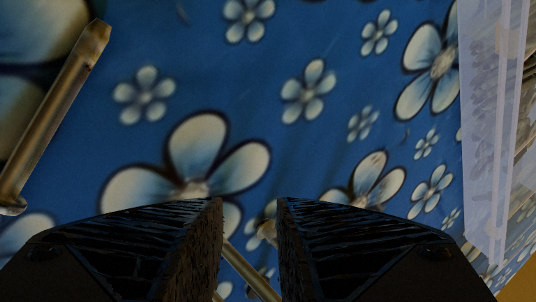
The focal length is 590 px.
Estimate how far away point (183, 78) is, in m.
0.156
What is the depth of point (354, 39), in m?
0.195
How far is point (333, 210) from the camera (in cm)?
11.9
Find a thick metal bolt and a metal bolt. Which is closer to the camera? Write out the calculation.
Thick metal bolt: at (52, 117), depth ≈ 12.8 cm
Metal bolt: at (242, 267), depth ≈ 18.4 cm
Comparison: 12.8 < 18.4
Closer: thick metal bolt
